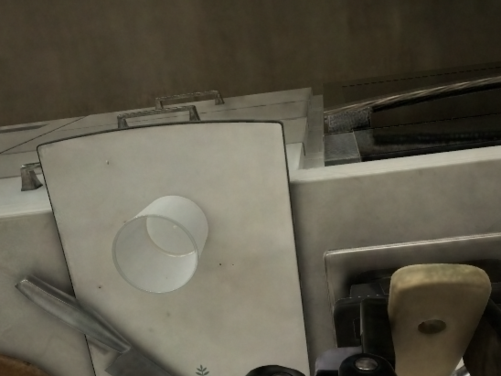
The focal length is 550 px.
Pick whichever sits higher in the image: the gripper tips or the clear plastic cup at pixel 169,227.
In the image, the clear plastic cup at pixel 169,227 appears higher than the gripper tips.

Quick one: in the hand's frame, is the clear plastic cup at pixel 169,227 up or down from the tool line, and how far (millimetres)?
It's 66 mm down in the gripper's frame.

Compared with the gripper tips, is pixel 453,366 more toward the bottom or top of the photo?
Pixel 453,366 is nearer the bottom of the photo than the gripper tips.

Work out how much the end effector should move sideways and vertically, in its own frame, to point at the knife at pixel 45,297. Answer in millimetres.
The gripper should go 280 mm left and 132 mm down.

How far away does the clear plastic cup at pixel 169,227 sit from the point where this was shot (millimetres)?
Close to 496 mm.

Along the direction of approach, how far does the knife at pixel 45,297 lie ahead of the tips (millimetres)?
Estimated 317 mm.

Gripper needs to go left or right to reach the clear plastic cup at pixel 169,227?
Left, that's it.

